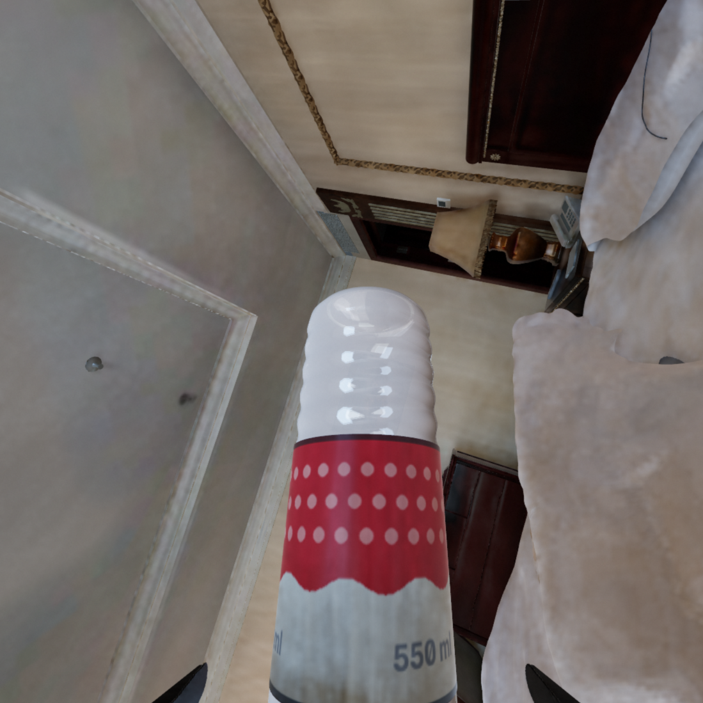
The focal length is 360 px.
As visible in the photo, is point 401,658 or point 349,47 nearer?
point 401,658

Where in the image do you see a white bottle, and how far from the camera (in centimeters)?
(351, 627), 11.0 centimeters

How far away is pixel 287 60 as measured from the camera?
60.95 inches

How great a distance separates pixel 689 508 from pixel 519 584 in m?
1.02

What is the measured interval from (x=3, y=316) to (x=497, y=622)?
7.068 ft

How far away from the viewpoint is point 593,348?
0.99 metres

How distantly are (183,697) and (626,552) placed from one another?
412 mm

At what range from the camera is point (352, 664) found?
107mm

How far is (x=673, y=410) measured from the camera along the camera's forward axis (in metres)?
0.40

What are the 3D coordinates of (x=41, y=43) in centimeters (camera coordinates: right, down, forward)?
(-102.5, -103.0, 123.5)

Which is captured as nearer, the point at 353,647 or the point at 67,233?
the point at 353,647

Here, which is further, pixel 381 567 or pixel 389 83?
pixel 389 83

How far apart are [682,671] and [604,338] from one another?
0.95 metres

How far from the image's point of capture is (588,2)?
97.8cm

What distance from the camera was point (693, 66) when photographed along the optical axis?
2.405 ft

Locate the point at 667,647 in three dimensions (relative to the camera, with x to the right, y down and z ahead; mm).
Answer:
(246, 228, 277)

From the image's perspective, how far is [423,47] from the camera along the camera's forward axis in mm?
1325

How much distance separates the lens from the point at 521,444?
2.088 feet
